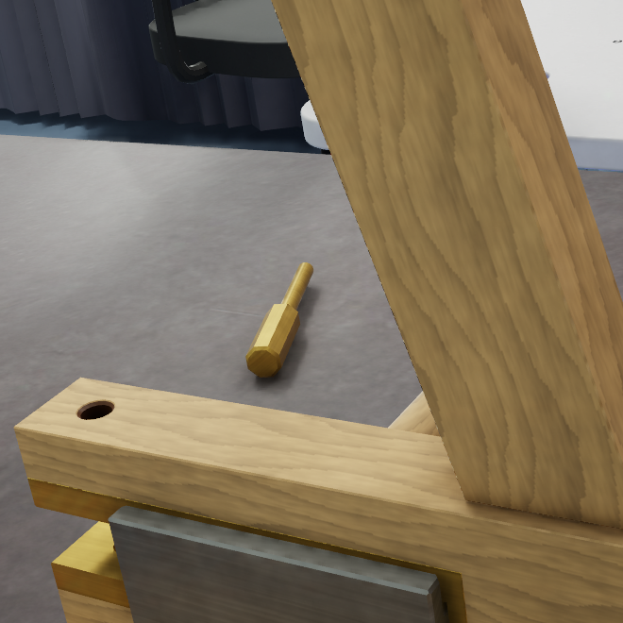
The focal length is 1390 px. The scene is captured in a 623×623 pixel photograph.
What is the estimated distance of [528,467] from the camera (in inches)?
8.75

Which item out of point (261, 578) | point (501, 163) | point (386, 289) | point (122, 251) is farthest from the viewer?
point (122, 251)

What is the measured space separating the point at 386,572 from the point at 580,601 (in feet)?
0.11

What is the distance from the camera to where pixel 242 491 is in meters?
0.25

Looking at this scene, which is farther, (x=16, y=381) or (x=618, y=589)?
(x=16, y=381)

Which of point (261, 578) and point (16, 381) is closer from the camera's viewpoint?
point (261, 578)

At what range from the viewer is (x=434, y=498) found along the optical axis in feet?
0.77

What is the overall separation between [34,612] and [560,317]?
203 mm

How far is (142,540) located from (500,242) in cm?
10.1

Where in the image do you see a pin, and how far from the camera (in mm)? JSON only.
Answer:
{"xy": [265, 357], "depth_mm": 455}

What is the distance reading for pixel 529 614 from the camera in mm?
231

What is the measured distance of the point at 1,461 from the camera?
436 mm

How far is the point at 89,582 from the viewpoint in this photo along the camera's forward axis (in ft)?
0.95

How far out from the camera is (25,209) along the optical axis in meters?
0.65

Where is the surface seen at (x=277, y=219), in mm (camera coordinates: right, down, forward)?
(-14, -39, 592)

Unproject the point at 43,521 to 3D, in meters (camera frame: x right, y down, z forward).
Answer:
(-0.077, 0.060, 0.399)

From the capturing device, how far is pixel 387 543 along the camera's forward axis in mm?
240

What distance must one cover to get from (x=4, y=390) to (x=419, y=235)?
29.7cm
